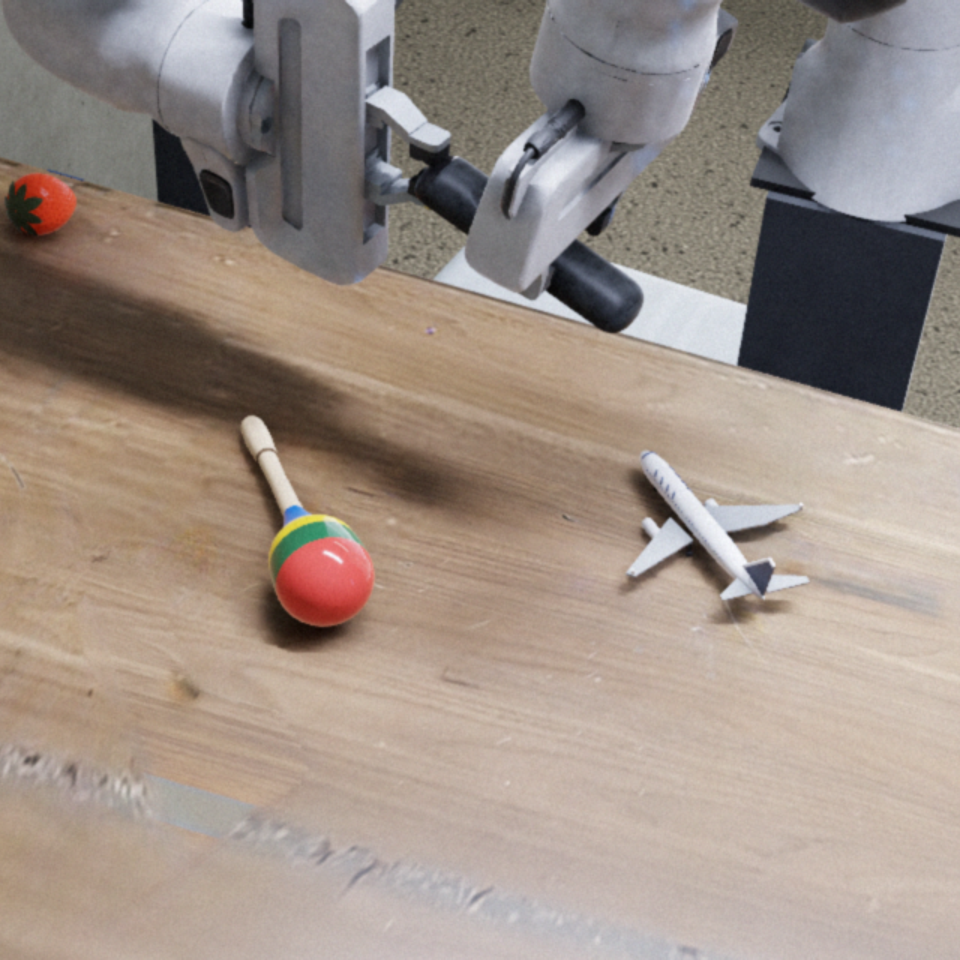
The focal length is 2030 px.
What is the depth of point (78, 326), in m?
1.33
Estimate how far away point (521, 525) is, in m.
1.25
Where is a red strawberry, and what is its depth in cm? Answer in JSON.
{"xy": [33, 210], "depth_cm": 137.0}
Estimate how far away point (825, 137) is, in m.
1.53
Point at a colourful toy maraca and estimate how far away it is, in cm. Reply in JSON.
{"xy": [330, 566], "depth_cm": 113.3}
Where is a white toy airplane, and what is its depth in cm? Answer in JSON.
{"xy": [750, 578], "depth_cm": 121.2}
